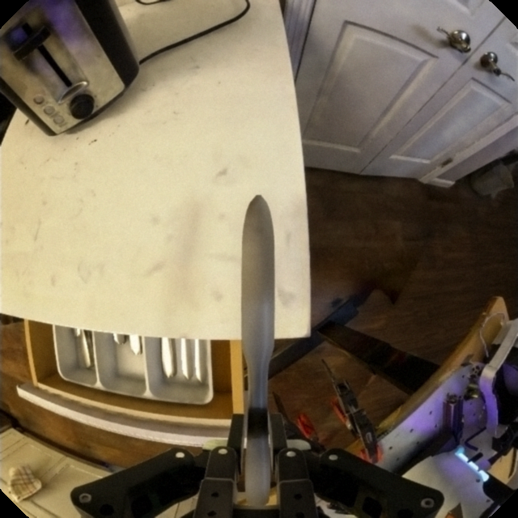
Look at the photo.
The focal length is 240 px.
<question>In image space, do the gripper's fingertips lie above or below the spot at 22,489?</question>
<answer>above</answer>
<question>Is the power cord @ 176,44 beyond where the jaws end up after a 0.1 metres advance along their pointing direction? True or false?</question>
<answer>false</answer>
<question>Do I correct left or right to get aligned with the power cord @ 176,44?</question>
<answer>left</answer>
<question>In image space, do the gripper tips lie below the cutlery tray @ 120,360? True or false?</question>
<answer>true</answer>
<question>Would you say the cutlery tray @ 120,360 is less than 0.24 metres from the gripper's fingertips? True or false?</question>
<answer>false</answer>
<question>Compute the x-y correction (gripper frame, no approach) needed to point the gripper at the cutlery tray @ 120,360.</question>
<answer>0.239 metres to the left / 0.051 metres down</answer>
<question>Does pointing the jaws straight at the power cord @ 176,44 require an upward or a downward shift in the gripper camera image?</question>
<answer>up</answer>
